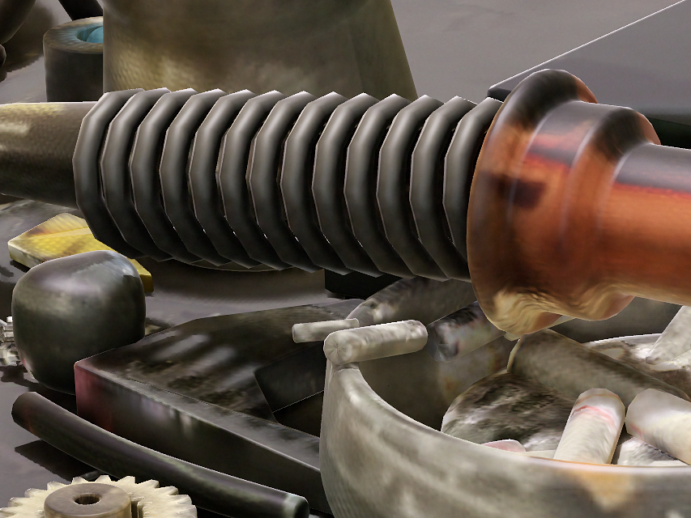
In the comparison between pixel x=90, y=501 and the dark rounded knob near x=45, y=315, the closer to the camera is pixel x=90, y=501.
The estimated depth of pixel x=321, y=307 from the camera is 0.56 m.
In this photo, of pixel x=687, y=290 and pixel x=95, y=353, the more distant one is pixel x=95, y=353.
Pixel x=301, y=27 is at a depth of 0.59 m.
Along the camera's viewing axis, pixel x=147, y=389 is 0.53 m out.
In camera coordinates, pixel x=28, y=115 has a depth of 0.58 m.
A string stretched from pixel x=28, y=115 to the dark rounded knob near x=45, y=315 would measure 0.05 m.
